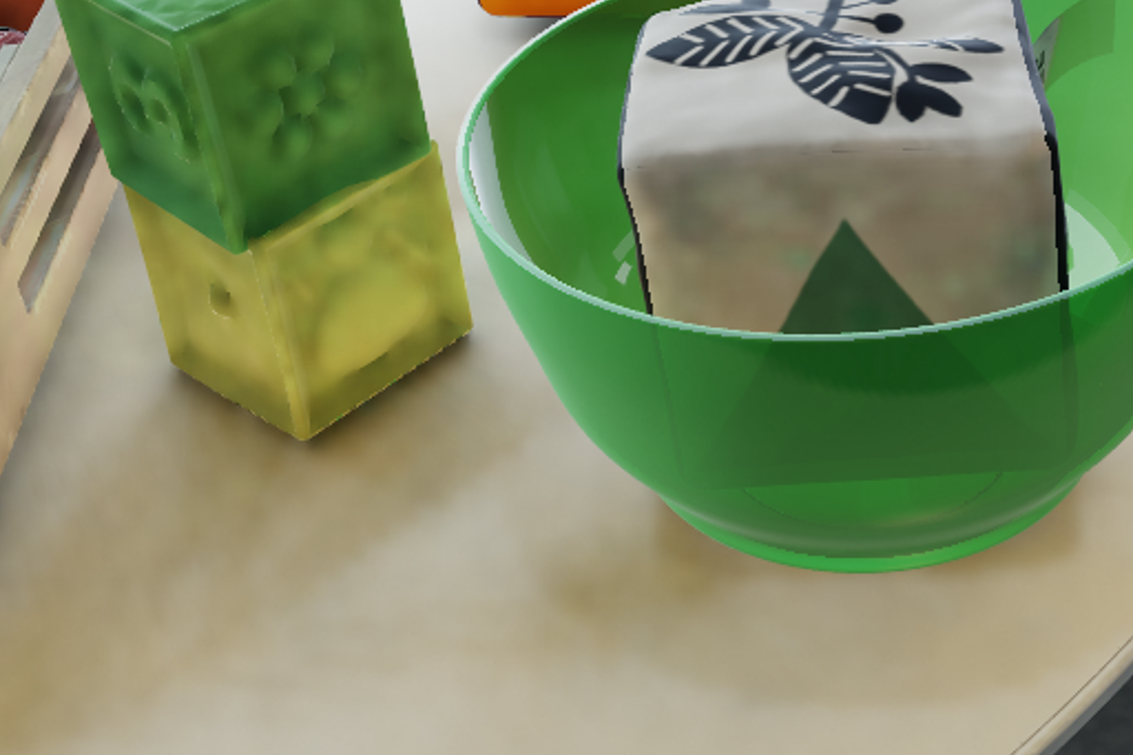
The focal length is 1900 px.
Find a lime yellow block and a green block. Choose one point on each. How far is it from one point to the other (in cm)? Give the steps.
Lime yellow block: at (282, 304), depth ≈ 42.1 cm
Green block: at (215, 25), depth ≈ 38.4 cm
Gap across the image ≈ 5.7 cm
Depth gap = 42.1 − 38.4 = 3.7 cm
Straight-line distance = √(gap across the image² + depth gap²) = √(5.7² + 3.7²) = 6.8 cm
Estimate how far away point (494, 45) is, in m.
0.593
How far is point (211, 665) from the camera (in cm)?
38.3
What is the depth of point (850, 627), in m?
0.372
